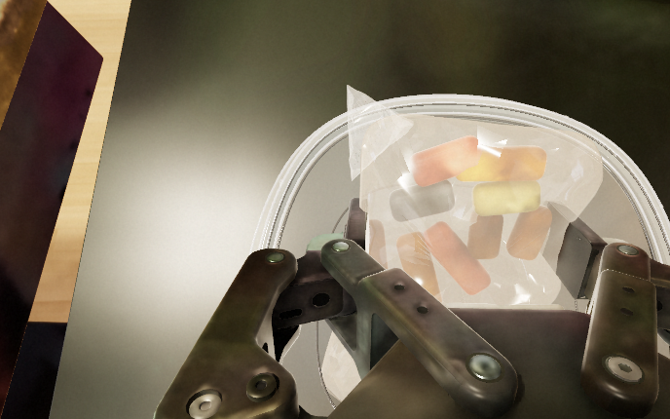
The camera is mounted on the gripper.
1. Give the depth of point <588, 47> relative to the camera. (Unit: centimetres) Answer in JSON.
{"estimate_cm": 26.2}
2. Depth of point <96, 143> from the viewer (centimetres)? Answer in JSON.
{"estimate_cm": 110.4}
3. distance camera point <216, 98>
(Unit: centimetres) Answer in JSON.
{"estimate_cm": 27.9}
4. how far is point <96, 143> from point <588, 47> in real life
(Unit: centimetres) Answer in JSON.
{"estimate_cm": 115.6}
5. What's the distance to point <78, 341> from the camera position (centimetres)? Answer in JSON.
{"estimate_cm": 24.0}
